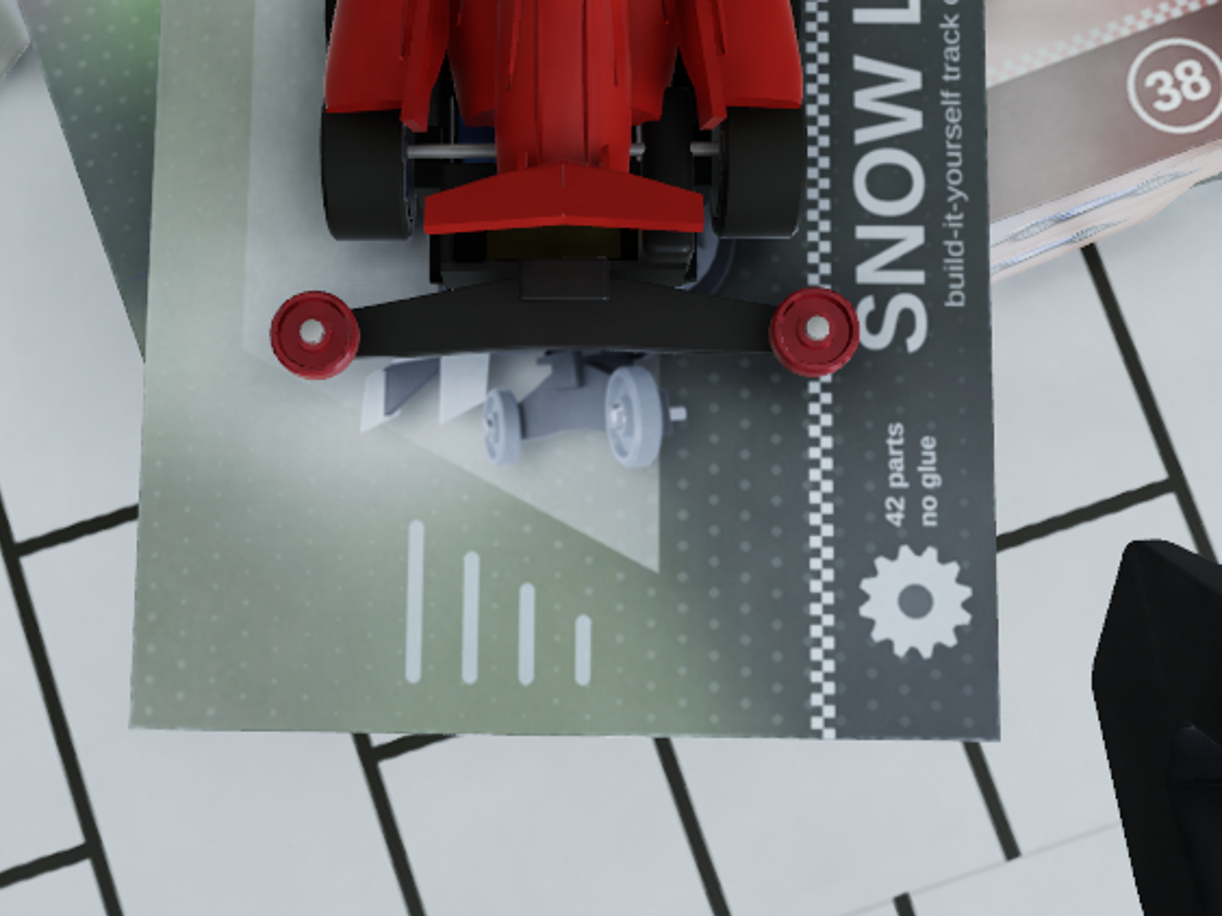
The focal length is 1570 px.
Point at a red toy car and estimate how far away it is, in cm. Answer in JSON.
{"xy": [550, 309], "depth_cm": 24.2}
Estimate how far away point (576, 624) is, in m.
0.250
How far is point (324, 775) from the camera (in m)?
0.374
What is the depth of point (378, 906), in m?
0.371
